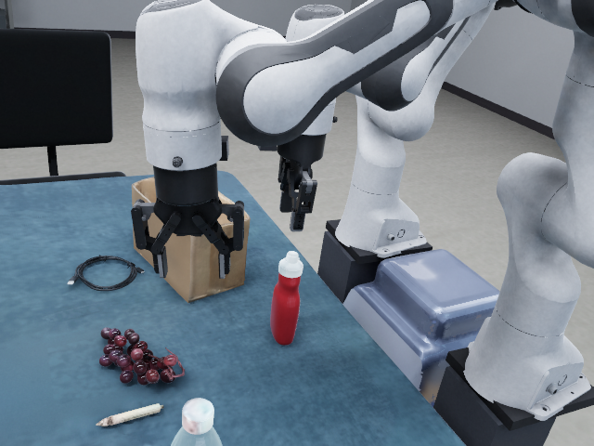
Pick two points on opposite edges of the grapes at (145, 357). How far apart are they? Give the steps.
Physical span: about 12.3 cm
Endpoints: (104, 354), (178, 360)
Span in pixels = sqrt((178 - 104)^2 + (360 - 354)^2) = 74 px
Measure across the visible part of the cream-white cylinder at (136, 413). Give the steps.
Physical span: about 9.5 cm
Endpoints: (96, 424), (163, 406)
Span in pixels = sqrt((163 - 96)^2 + (424 - 406)^2) = 69 px
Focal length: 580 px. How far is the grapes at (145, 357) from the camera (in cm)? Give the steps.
Depth = focal length * physical span / span in pixels = 580 * 12.3 / 74 = 96.4 cm
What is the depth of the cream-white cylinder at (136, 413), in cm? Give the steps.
Depth = focal length * physical span / span in pixels = 580 * 9.5 / 69 = 79.9 cm
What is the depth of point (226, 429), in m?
0.850
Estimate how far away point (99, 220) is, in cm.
133.5
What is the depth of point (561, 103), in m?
0.771
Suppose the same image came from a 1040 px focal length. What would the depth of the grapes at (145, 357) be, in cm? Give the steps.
Depth = focal length * physical span / span in pixels = 1040 * 12.3 / 74 = 172.9 cm
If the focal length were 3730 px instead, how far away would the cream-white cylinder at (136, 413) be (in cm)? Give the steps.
Depth = focal length * physical span / span in pixels = 3730 * 9.5 / 69 = 513.6 cm
